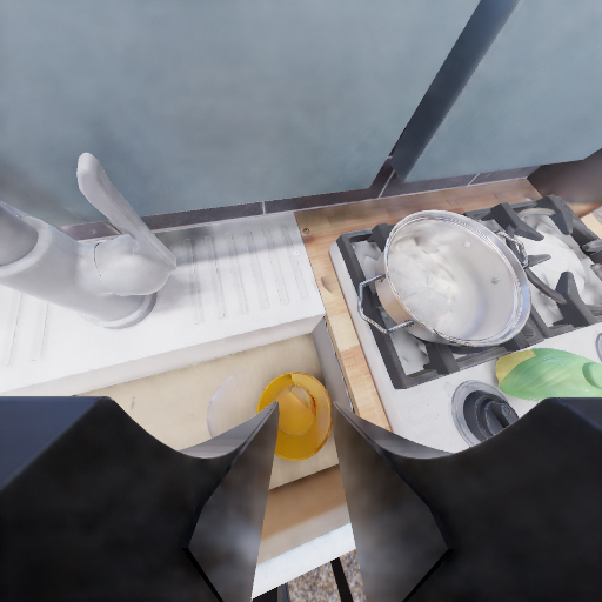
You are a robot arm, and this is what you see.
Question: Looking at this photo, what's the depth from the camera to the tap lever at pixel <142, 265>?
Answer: About 11.8 centimetres

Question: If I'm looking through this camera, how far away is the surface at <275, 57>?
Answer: About 8.1 centimetres

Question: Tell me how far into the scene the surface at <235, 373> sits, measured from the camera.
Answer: About 24.0 centimetres

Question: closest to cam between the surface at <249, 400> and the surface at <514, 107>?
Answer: The surface at <514, 107>

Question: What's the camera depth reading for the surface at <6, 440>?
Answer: About 1.4 centimetres

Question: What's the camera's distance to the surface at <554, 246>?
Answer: About 20.9 centimetres

